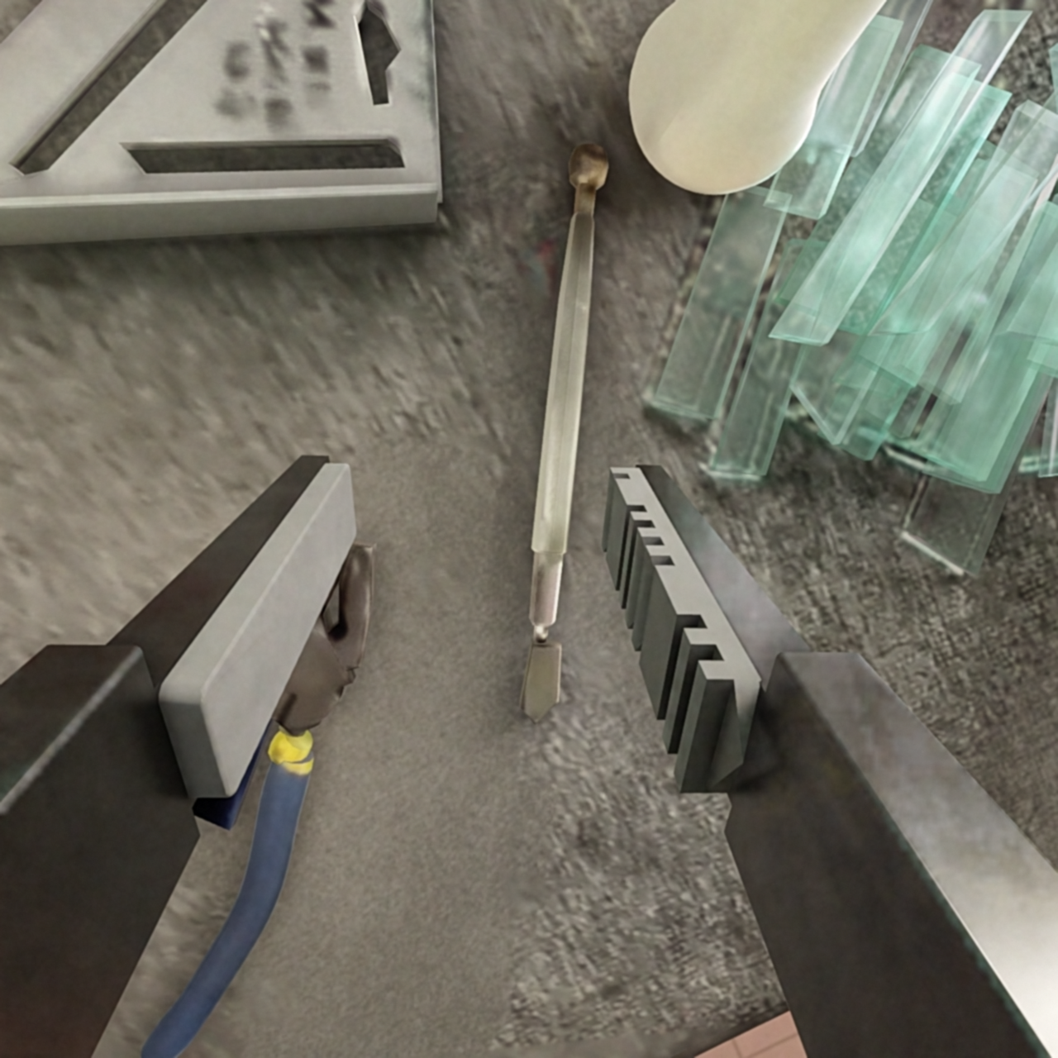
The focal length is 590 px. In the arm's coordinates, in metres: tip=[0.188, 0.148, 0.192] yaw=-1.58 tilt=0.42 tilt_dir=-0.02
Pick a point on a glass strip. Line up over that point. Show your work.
Glass strip: pixel (698, 340)
Where the gripper would land: (488, 500)
Offset right in the image ≈ 0.069 m
Offset up in the image ≈ 0.055 m
Image right, in the arm's axes = (cos(yaw), sin(yaw)) = (cos(-1.58), sin(-1.58)) = (-0.009, -1.000)
Image up, in the arm's axes = (-sin(yaw), cos(yaw)) = (1.000, -0.009)
Move = offset right × image right + offset up × image up = 0.069 × (-0.009, -1.000) + 0.055 × (1.000, -0.009) = (0.054, -0.069) m
Goal = tip + move = (0.188, 0.148) + (0.054, -0.069) = (0.242, 0.079) m
Length of the move = √(0.054² + (-0.069)²) = 0.088 m
Lined up already (within 0.02 m)? 0.088 ≥ 0.02, so no
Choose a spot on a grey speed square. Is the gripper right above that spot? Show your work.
Grey speed square: pixel (262, 67)
Where the gripper would land: (488, 500)
Offset right in the image ≈ -0.070 m
Offset up in the image ≈ 0.129 m
Image right, in the arm's axes = (cos(yaw), sin(yaw)) = (cos(-1.58), sin(-1.58)) = (-0.009, -1.000)
Image up, in the arm's axes = (-sin(yaw), cos(yaw)) = (1.000, -0.009)
Move = offset right × image right + offset up × image up = -0.070 × (-0.009, -1.000) + 0.129 × (1.000, -0.009) = (0.130, 0.069) m
Goal = tip + move = (0.188, 0.148) + (0.130, 0.069) = (0.318, 0.217) m
Length of the move = √(0.130² + 0.069²) = 0.147 m
Lined up (within 0.02 m)? 0.147 ≥ 0.02, so no
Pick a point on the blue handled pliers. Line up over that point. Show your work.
Blue handled pliers: pixel (280, 817)
Where the gripper would land: (488, 500)
Offset right in the image ≈ -0.063 m
Offset up in the image ≈ -0.101 m
Image right, in the arm's axes = (cos(yaw), sin(yaw)) = (cos(-1.58), sin(-1.58)) = (-0.009, -1.000)
Image up, in the arm's axes = (-sin(yaw), cos(yaw)) = (1.000, -0.009)
Move = offset right × image right + offset up × image up = -0.063 × (-0.009, -1.000) + (-0.101) × (1.000, -0.009) = (-0.100, 0.064) m
Goal = tip + move = (0.188, 0.148) + (-0.100, 0.064) = (0.088, 0.212) m
Length of the move = √((-0.100)² + 0.064²) = 0.119 m
Lined up already (within 0.02 m)? 0.119 ≥ 0.02, so no
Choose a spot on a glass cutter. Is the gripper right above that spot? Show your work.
Glass cutter: pixel (549, 564)
Where the gripper would land: (488, 500)
Offset right in the image ≈ 0.020 m
Offset up in the image ≈ -0.020 m
Image right, in the arm's axes = (cos(yaw), sin(yaw)) = (cos(-1.58), sin(-1.58)) = (-0.009, -1.000)
Image up, in the arm's axes = (-sin(yaw), cos(yaw)) = (1.000, -0.009)
Move = offset right × image right + offset up × image up = 0.020 × (-0.009, -1.000) + (-0.020) × (1.000, -0.009) = (-0.020, -0.020) m
Goal = tip + move = (0.188, 0.148) + (-0.020, -0.020) = (0.168, 0.128) m
Length of the move = √((-0.020)² + (-0.020)²) = 0.028 m
Lined up (within 0.02 m)? 0.028 ≥ 0.02, so no
